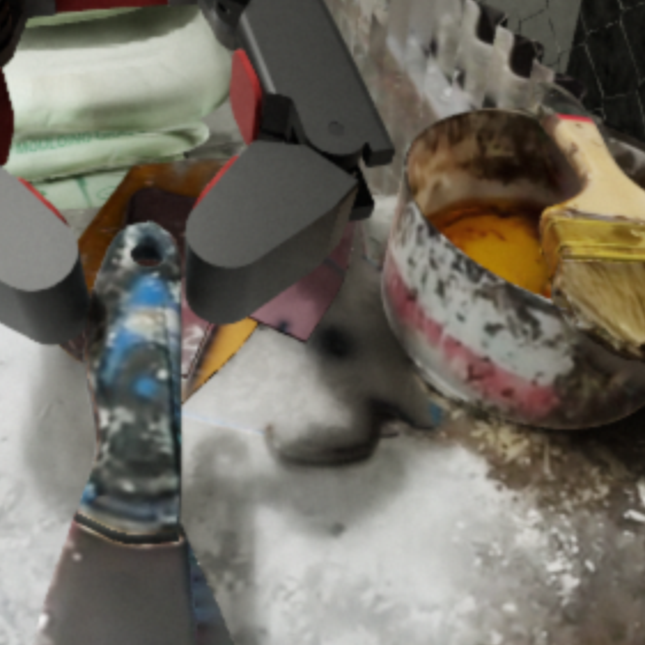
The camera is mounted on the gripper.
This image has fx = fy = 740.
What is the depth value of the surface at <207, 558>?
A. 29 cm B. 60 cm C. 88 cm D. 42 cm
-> A
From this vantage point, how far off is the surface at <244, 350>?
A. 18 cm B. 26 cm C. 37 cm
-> C
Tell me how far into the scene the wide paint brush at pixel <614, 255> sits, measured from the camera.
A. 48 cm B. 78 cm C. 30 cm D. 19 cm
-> C
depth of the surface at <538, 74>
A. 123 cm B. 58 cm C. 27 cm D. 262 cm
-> B
